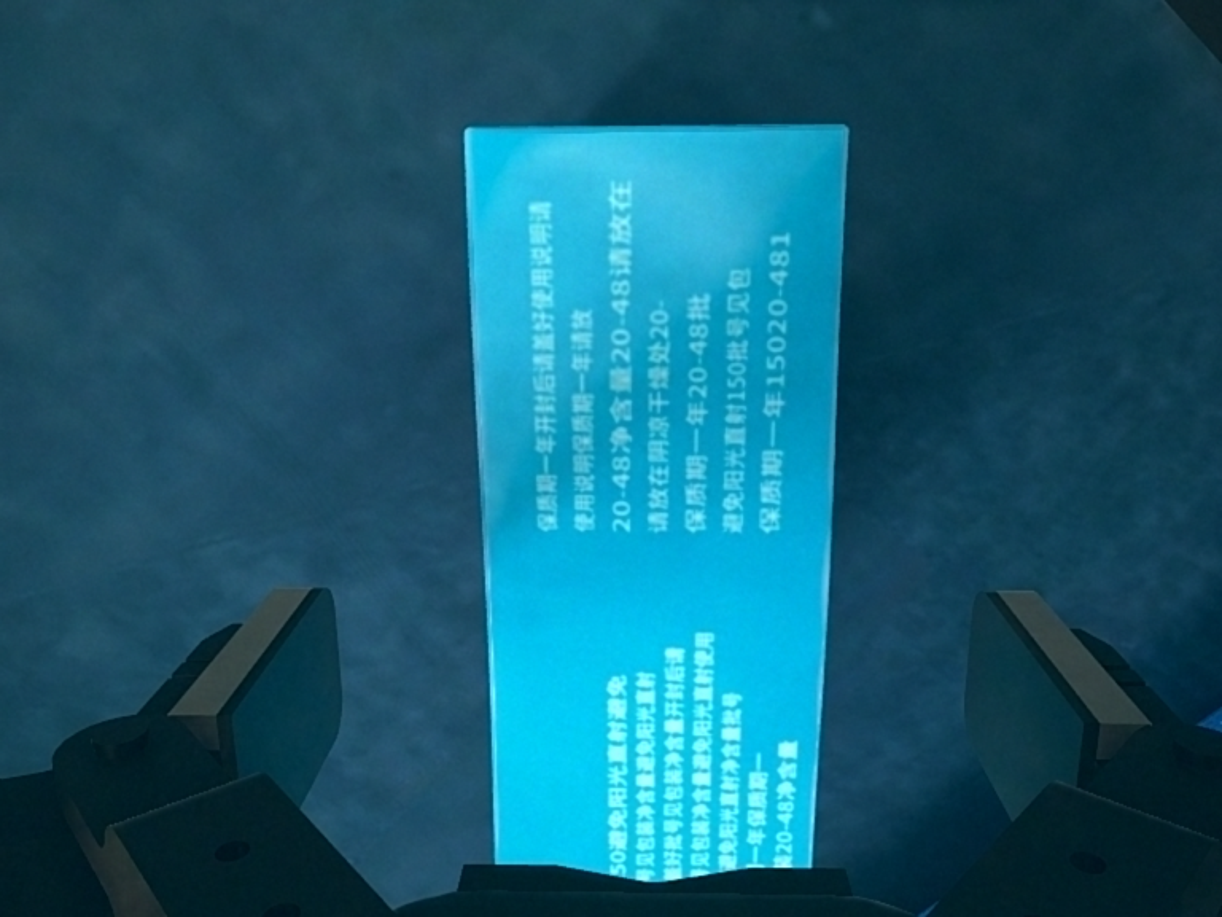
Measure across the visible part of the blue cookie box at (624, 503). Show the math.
Physical size ≈ 5.1 cm
Endpoints: (480, 504), (831, 502)
Size in pixels = sqrt((831 - 480)^2 + (504 - 502)^2) = 351 px
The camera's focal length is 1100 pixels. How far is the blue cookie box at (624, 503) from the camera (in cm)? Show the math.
Depth = focal length * physical size / size in pixels = 1100 * 5.1 / 351 = 16.0 cm
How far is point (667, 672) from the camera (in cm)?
16.7
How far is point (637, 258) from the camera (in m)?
0.15
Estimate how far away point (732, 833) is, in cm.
17.4
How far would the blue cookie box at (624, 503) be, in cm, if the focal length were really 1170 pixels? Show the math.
Depth = focal length * physical size / size in pixels = 1170 * 5.1 / 351 = 17.0 cm
